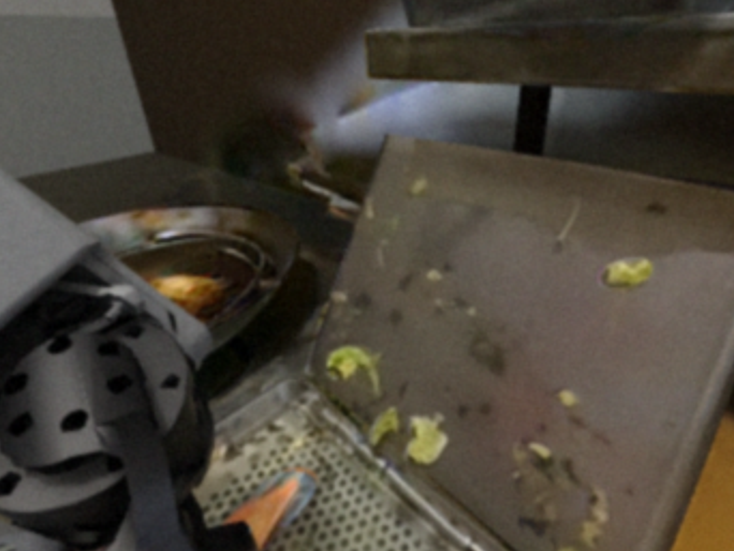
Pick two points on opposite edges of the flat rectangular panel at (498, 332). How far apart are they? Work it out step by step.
Actual span ≈ 28.8 cm
Edge pixels: (339, 273), (723, 416)
Apparent span = sqrt((723 - 339)^2 + (416 - 273)^2) = 410 px
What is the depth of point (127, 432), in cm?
10.8
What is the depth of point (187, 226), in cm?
72.9
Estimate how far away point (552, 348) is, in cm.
26.0
